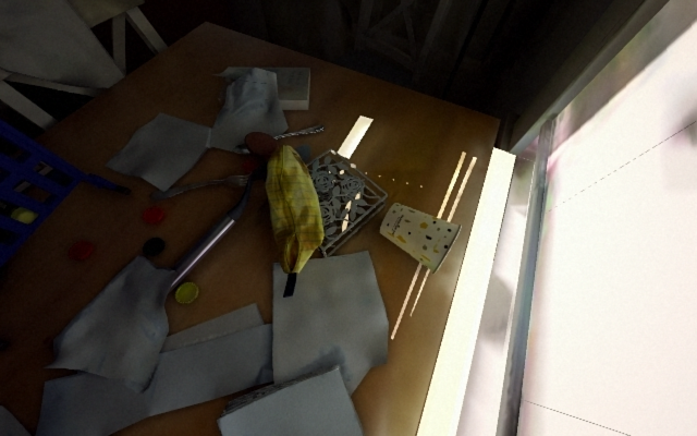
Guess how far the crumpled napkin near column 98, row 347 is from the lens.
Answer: 33.9 cm
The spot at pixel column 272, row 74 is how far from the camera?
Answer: 51.6 cm
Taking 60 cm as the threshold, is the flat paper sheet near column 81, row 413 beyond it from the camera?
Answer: no
